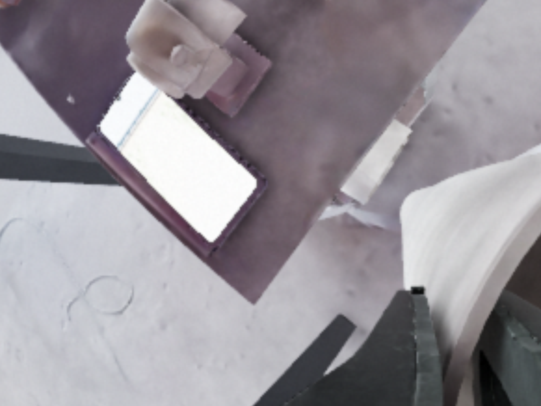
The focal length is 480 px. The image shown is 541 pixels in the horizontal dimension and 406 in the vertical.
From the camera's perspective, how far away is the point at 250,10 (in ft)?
1.299

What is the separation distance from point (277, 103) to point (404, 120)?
2.498 feet

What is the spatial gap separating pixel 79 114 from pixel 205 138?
0.497ft

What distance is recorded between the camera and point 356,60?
0.372 meters

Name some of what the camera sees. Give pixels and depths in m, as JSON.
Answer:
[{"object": "grey metal pipe fitting", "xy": [164, 27], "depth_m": 0.287}, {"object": "mobile phone", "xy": [184, 151], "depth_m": 0.410}]

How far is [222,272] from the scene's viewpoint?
0.421 metres

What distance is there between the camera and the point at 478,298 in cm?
6.0

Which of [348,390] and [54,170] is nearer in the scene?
[348,390]

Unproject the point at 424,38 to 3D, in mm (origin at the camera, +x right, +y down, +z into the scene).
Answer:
(119, -132, 354)

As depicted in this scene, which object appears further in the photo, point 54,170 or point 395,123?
point 395,123

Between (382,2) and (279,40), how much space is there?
9.0 cm

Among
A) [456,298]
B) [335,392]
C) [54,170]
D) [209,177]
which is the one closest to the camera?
[335,392]

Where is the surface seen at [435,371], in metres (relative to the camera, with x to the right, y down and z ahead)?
(0.017, 0.018, 0.048)

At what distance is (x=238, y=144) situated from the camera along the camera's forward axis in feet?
1.335

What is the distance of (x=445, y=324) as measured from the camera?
0.235 ft

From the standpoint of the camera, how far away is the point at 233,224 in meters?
0.403

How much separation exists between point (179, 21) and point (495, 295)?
10.71 inches

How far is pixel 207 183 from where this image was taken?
406mm
